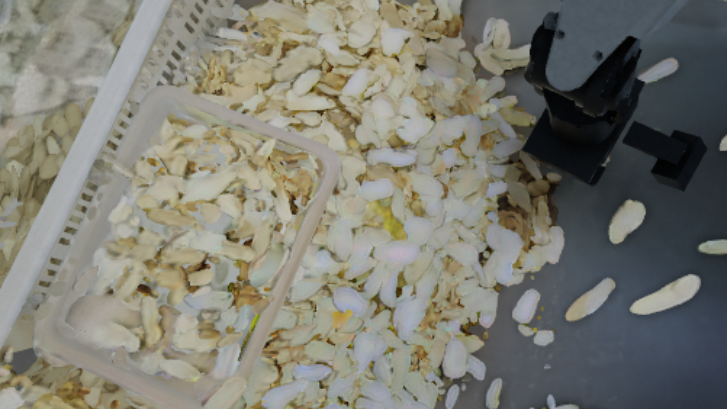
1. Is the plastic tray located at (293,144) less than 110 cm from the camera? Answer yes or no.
yes
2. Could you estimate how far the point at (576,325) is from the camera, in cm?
80.1 cm
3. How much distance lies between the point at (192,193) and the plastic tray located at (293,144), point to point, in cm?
10.2 cm
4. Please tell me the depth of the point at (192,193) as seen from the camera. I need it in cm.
76.5 cm
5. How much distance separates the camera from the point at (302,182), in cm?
77.3 cm
